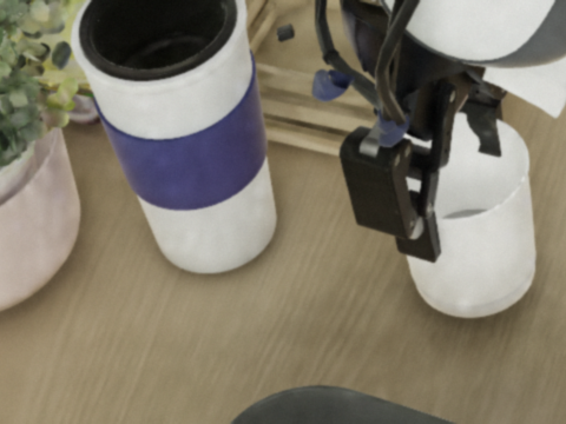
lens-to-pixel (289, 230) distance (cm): 122
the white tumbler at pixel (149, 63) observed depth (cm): 118
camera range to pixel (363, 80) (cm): 97
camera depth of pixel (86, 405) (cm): 117
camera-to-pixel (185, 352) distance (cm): 118
